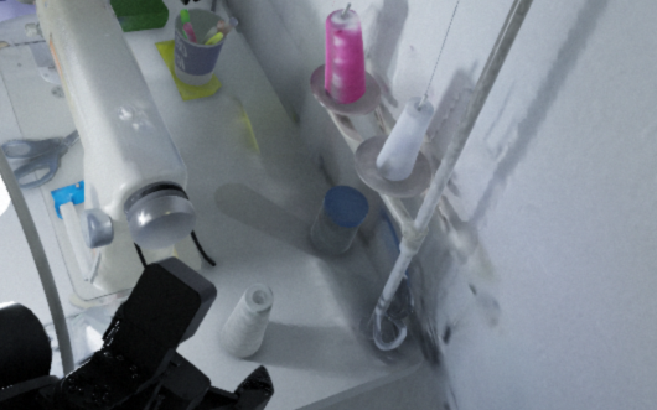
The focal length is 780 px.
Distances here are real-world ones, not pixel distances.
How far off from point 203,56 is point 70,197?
0.307 m

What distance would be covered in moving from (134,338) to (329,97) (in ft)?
1.792

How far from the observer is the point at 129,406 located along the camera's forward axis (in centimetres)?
57.0

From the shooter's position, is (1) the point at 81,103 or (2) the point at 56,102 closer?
(1) the point at 81,103

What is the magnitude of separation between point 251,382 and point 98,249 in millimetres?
364

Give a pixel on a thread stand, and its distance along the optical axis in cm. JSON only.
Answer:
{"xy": [419, 172], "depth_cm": 96.5}

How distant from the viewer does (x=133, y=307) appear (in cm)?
52.9

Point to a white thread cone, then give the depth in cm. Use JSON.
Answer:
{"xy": [410, 133], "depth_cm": 88.4}

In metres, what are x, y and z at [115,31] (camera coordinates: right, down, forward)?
(-0.273, -0.223, 0.994)

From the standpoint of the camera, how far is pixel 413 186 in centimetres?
95.0

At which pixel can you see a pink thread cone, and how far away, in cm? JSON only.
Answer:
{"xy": [343, 66], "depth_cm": 96.3}

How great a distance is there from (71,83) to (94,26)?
8.4 centimetres

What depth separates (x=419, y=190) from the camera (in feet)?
3.081

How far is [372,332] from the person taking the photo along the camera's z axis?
3.528 feet

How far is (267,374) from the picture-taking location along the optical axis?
28.01 inches

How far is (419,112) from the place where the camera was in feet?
2.854

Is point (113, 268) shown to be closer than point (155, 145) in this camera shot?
No

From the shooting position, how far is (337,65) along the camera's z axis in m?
0.963

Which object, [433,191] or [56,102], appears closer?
[433,191]

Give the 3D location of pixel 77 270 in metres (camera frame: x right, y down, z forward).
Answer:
(-0.329, 0.086, 1.024)
